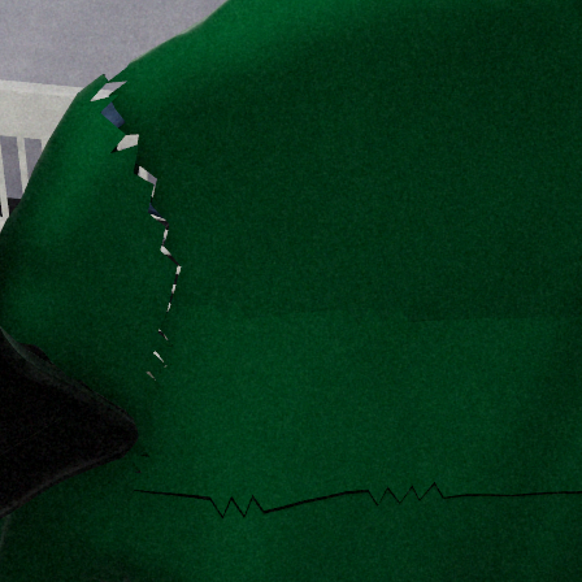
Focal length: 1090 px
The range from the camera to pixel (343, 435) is 36.2 cm.
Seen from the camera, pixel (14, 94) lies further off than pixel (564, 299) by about 54.7 cm.
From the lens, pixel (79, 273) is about 31.8 cm away.
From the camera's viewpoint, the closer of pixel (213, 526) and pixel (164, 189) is pixel (164, 189).
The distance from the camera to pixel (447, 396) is 35.8 cm.
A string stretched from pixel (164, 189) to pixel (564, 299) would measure 12.6 cm.
